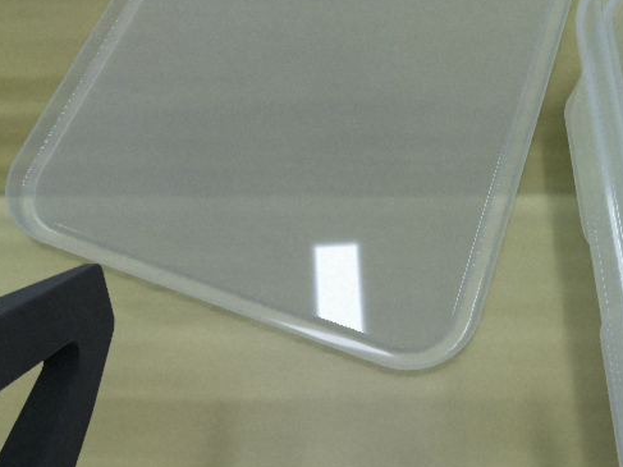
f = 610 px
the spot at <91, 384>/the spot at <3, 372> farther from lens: spot at <91, 384>
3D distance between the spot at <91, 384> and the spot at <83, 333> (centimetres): 1.0
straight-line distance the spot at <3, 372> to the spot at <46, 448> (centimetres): 1.9
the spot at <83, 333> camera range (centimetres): 10.3
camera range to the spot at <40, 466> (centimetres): 9.2
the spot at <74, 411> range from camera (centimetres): 10.0
